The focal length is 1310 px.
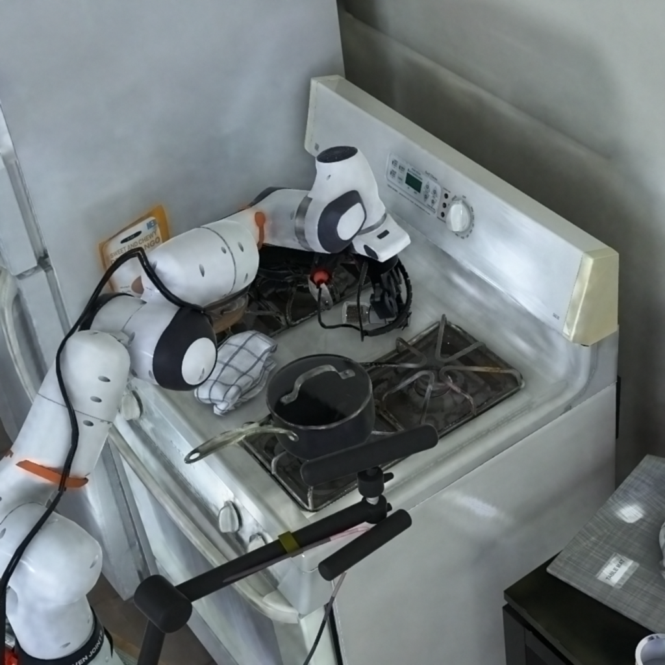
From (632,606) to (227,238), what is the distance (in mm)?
840

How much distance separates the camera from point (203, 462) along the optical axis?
216.8 centimetres

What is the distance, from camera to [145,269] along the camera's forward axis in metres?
1.835

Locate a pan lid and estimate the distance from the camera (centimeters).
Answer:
(335, 402), 200.9 centimeters

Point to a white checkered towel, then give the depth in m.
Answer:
(241, 354), 2.230 m

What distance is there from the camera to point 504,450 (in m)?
2.096

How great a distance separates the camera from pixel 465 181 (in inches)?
85.56

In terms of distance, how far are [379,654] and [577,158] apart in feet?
2.991

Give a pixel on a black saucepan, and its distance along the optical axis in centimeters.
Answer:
(306, 449), 202.0 centimeters

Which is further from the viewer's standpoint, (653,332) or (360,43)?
(360,43)

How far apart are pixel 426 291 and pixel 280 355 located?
0.983 ft

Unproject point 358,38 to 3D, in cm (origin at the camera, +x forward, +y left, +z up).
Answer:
(269.0, -5.3, 60.5)

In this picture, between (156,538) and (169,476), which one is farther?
(156,538)

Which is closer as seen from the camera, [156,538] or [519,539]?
[519,539]

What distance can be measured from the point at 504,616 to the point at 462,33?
1.037 m

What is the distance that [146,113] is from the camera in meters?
2.338

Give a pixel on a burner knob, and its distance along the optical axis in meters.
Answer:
(132, 409), 2.335 meters

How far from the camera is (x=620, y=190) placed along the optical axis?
220.0cm

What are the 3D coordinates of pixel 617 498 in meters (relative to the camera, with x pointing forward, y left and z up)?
(2.177, -0.475, -0.277)

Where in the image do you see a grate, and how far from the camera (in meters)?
[452,428], 2.115 meters

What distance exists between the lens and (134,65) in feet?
7.463

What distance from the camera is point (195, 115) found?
2402mm
